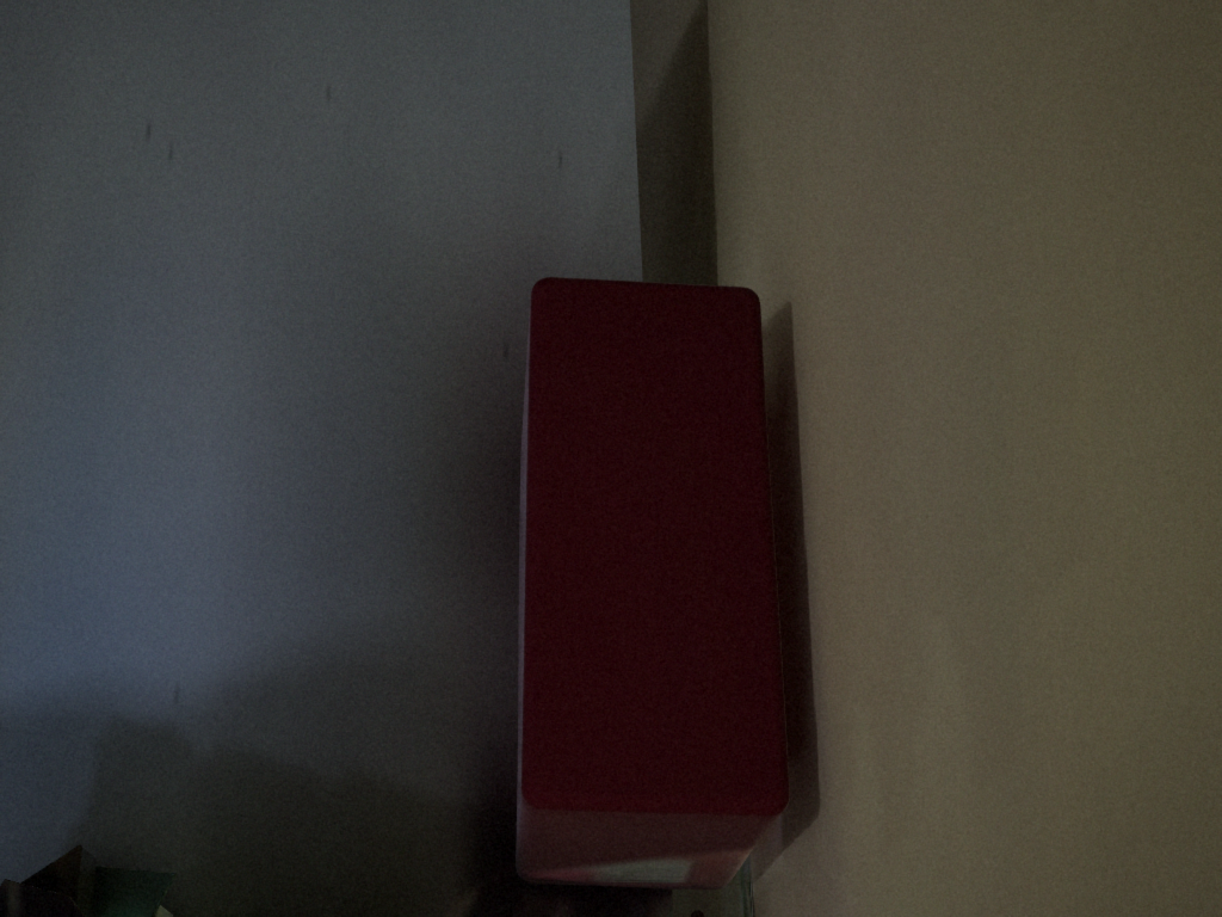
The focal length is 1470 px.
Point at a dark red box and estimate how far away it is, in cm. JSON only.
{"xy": [695, 720], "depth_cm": 53.6}
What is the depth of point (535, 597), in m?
0.552
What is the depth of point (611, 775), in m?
0.525
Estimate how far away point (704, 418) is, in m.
0.589
